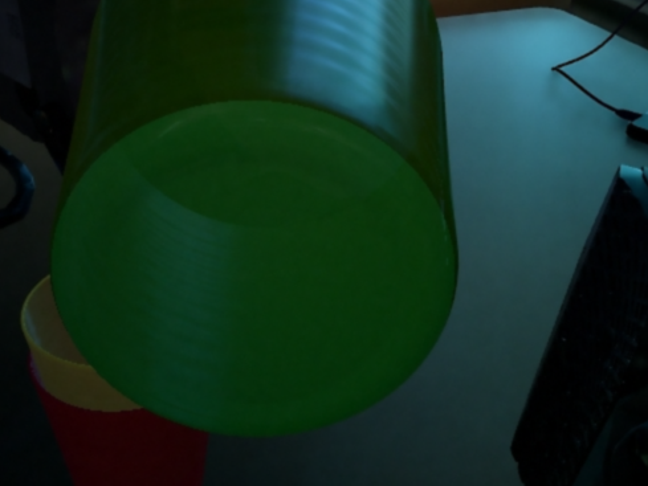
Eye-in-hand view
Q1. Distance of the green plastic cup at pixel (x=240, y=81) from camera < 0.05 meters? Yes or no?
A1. no

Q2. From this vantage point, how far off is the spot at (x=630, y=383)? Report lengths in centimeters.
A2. Depth: 8.4 centimeters.

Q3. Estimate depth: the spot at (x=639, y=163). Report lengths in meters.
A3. About 0.675 meters from the camera.

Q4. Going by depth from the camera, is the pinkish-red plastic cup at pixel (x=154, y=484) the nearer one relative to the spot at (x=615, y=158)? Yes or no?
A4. yes

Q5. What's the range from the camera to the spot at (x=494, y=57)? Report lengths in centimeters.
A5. About 87.1 centimeters.

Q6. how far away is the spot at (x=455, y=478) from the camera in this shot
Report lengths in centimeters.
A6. About 39.2 centimeters.

